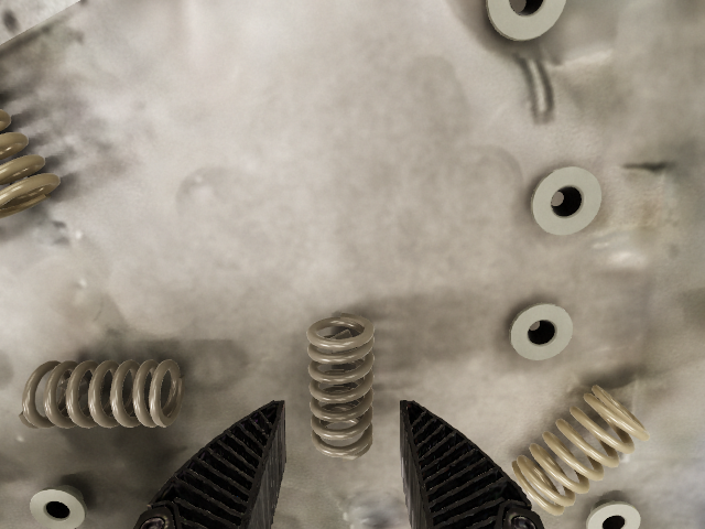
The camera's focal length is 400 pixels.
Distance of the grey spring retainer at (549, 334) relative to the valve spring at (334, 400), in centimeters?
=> 9.2 cm.
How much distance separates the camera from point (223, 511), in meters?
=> 0.096 m.
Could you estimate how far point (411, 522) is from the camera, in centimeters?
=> 11.8 cm.
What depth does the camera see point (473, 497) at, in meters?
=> 0.098 m.
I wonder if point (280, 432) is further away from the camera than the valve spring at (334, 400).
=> No.
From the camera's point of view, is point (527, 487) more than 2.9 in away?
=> Yes.
